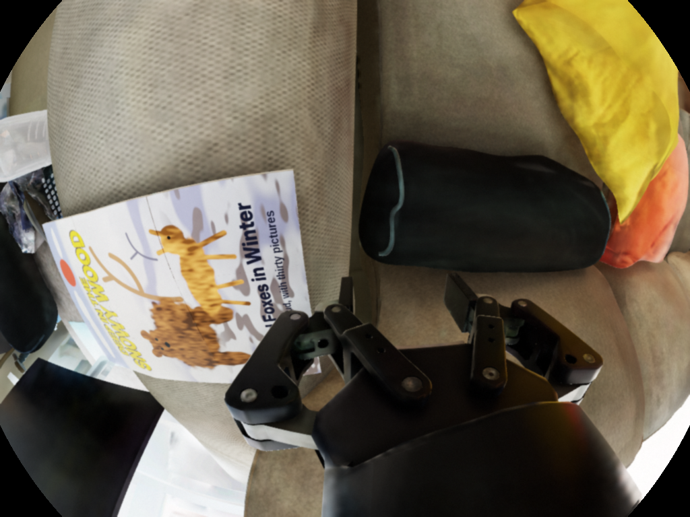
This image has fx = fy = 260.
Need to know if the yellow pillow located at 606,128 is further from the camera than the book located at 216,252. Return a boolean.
true
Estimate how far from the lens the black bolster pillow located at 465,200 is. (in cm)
around 25.2 centimeters
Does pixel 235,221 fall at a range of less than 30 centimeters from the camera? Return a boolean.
true
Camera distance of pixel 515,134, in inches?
around 13.6 inches
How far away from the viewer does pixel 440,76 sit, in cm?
around 30.3 centimeters
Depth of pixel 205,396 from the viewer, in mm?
around 193 millimeters
